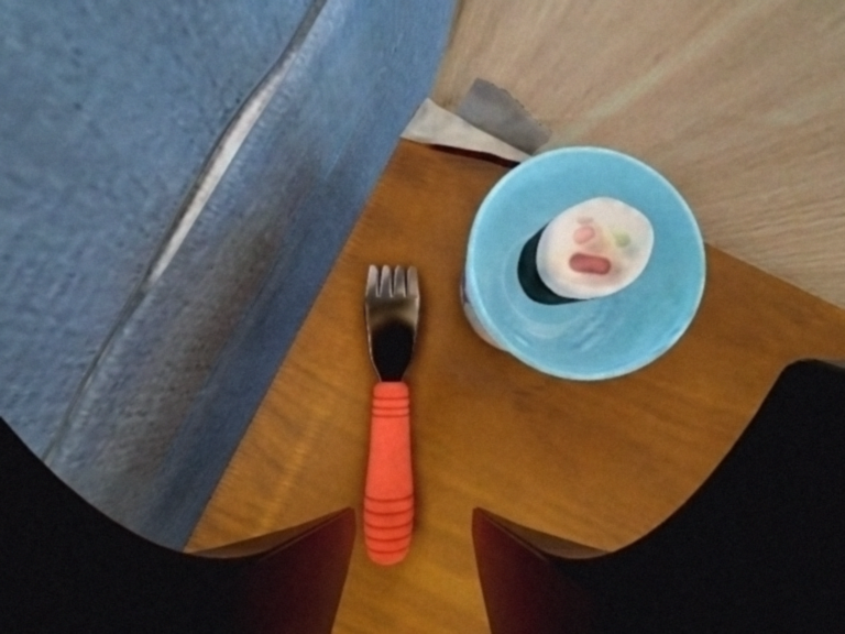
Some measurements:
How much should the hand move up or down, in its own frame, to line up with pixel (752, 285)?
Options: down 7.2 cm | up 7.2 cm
up 7.2 cm
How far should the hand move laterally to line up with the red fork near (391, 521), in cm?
left 1.1 cm
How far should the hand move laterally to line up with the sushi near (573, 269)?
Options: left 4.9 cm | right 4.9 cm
right 4.9 cm
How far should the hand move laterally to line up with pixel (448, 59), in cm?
right 1.5 cm
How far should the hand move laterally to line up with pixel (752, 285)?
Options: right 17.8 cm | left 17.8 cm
right 17.8 cm
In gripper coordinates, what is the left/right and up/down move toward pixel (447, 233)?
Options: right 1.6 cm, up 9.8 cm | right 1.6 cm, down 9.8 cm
right 1.6 cm, up 9.8 cm
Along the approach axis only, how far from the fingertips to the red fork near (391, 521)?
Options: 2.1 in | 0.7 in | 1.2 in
0.7 in
